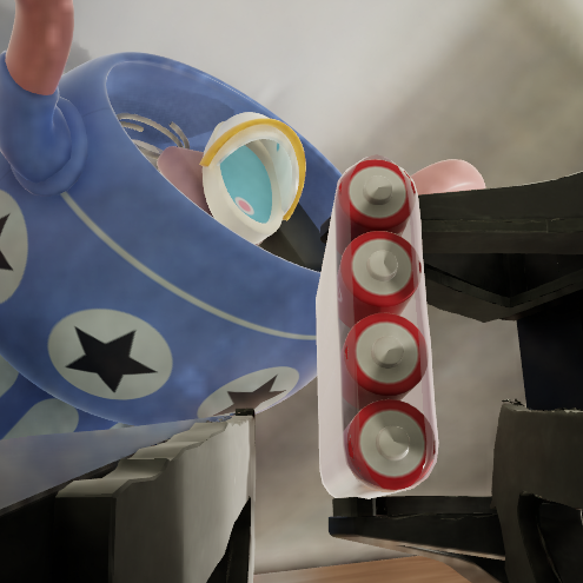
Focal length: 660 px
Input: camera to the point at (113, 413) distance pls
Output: Around 0.231 metres
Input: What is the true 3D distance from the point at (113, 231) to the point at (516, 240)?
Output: Around 0.119 metres
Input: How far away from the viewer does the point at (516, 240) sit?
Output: Around 0.112 metres
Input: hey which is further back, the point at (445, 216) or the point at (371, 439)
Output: The point at (445, 216)
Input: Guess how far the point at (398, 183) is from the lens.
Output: Around 0.086 metres
